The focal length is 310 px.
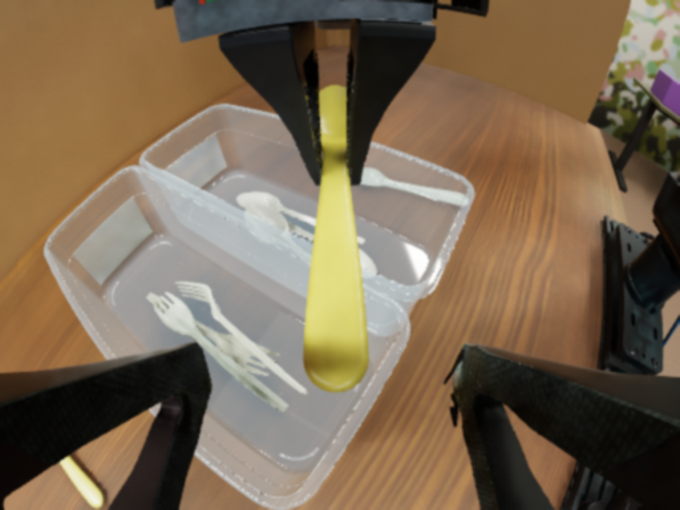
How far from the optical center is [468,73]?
65.6 centimetres

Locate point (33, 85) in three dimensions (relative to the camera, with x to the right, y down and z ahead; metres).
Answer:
(-0.428, -0.237, 0.233)

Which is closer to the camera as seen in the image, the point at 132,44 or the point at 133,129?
the point at 132,44

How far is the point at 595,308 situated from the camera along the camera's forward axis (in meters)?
0.269

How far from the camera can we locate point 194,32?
6.2 cm

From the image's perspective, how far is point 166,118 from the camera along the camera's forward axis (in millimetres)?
482

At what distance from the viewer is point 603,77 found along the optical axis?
451 millimetres

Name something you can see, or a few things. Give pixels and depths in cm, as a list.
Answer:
- white spoon (263, 198): 34.3 cm
- white fork (227, 344): 24.5 cm
- yellow spoon (334, 336): 9.9 cm

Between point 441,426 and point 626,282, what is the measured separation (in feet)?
0.829

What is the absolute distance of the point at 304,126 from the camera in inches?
4.05

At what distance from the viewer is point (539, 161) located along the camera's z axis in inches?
17.09

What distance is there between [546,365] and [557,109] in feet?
2.750

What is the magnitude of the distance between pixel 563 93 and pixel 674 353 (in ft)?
4.924

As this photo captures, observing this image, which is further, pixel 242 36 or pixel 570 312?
pixel 570 312

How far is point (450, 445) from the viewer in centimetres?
20.3

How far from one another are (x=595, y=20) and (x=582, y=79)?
0.507ft

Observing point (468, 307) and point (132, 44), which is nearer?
point (468, 307)

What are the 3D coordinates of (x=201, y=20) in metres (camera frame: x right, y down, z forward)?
(-0.037, -0.062, 0.060)
